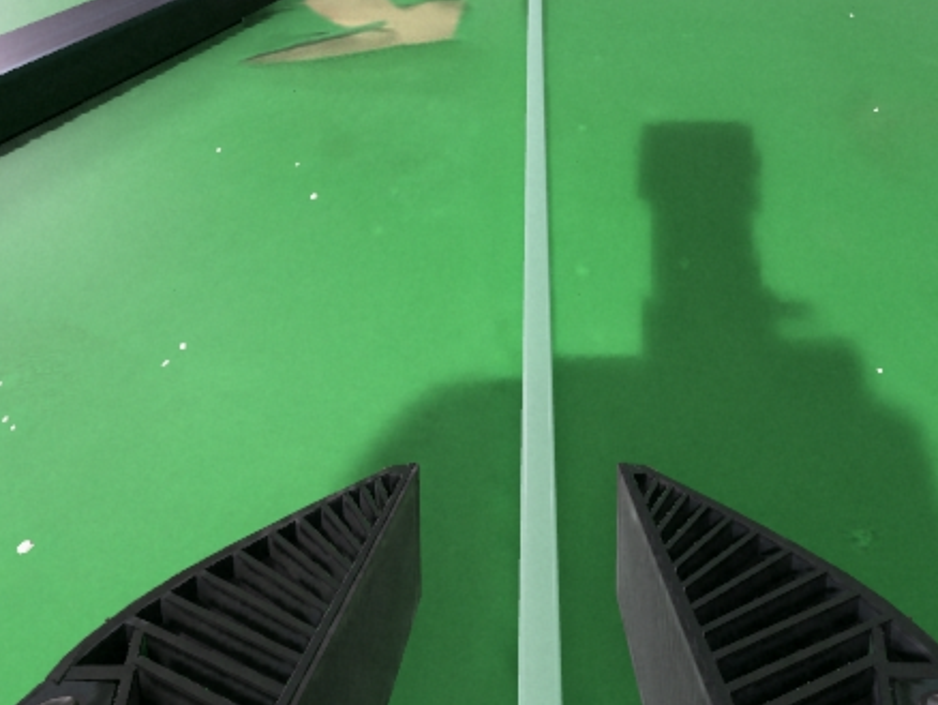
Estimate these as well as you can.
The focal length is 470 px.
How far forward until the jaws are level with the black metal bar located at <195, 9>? Around 8.7 inches forward.
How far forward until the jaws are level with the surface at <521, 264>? Around 4.0 inches forward.
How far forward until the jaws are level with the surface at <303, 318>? Around 3.3 inches forward.
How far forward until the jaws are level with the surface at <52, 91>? Around 6.5 inches forward.
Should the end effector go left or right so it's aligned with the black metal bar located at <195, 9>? Easy: left.
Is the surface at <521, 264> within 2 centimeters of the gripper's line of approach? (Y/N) N
